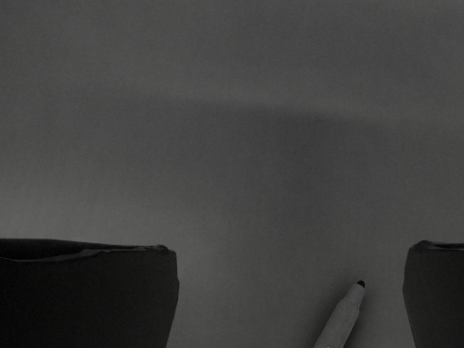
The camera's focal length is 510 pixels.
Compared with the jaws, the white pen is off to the right.
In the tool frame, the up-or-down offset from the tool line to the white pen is 0.09 m down.
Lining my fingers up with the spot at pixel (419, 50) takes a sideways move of 0.07 m to the right.
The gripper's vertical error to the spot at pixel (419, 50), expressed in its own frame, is 0.03 m down.
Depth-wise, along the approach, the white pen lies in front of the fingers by 0.06 m.
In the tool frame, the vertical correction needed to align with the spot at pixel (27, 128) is 0.04 m down.
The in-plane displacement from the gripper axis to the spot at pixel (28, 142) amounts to 0.10 m to the left and 0.04 m down.
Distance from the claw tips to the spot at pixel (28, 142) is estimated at 0.15 m.
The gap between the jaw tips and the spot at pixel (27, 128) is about 0.15 m.
